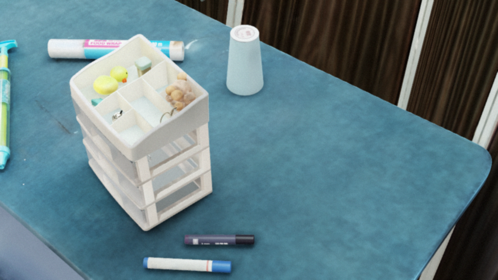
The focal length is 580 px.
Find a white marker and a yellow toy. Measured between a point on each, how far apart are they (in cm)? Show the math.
White marker: at (165, 265), depth: about 97.0 cm
Yellow toy: at (104, 84), depth: about 99.2 cm
Gap in the image plane: about 32.0 cm
Depth gap = 99.2 - 97.0 = 2.2 cm
Straight-line distance = sqrt(gap in the image plane^2 + depth gap^2) = sqrt(32.0^2 + 2.2^2) = 32.1 cm
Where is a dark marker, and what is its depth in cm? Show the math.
Location: (214, 238)
Edge pixels: (184, 239), (235, 239)
Apparent size = 235 - 184 = 51 px
True size: about 8.7 cm
Depth = focal length * true size / apparent size = 580 * 8.7 / 51 = 98.9 cm
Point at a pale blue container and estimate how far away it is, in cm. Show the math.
Location: (249, 60)
Edge pixels: (243, 95), (249, 25)
Apparent size = sqrt((249 - 243)^2 + (95 - 25)^2) = 70 px
True size: about 15.4 cm
Depth = focal length * true size / apparent size = 580 * 15.4 / 70 = 127.6 cm
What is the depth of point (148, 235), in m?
1.03
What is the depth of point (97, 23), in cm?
149.2
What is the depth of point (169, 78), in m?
1.01
